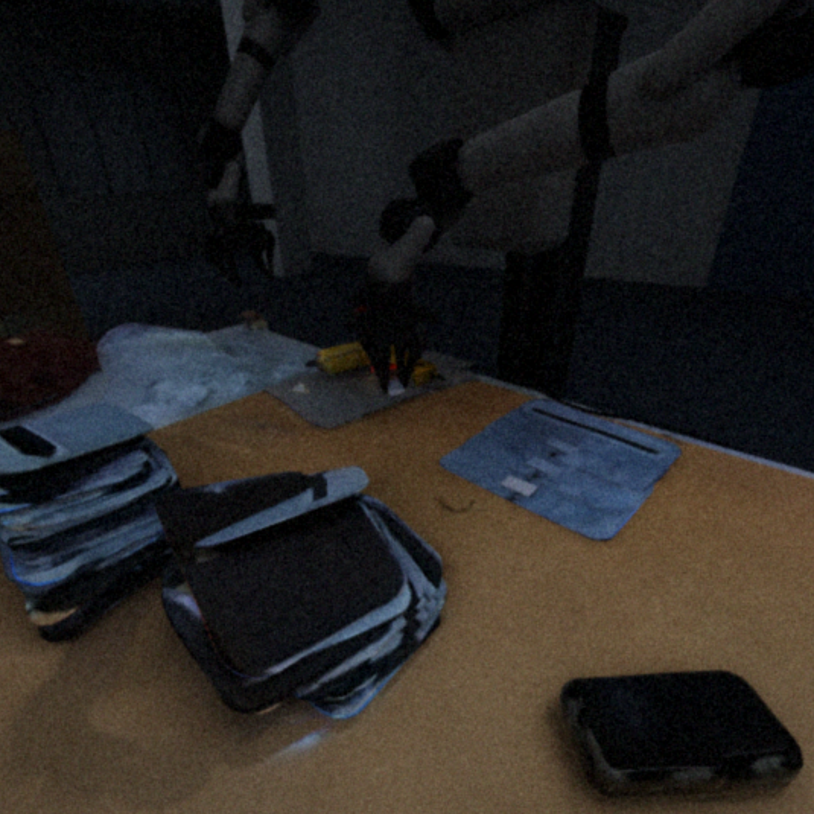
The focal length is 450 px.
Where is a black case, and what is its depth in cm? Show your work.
Pixel: (694, 715)
Edge pixels: (569, 741), (784, 728)
Span in pixels = √((784 − 569)² + (741 − 728)²) = 215 px
Real span ≈ 11.0 cm
Depth = focal length × real span / span in pixels = 450 × 11.0 / 215 = 23.0 cm
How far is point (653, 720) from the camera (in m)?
0.245
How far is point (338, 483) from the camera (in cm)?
38.1
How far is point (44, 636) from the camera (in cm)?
34.4
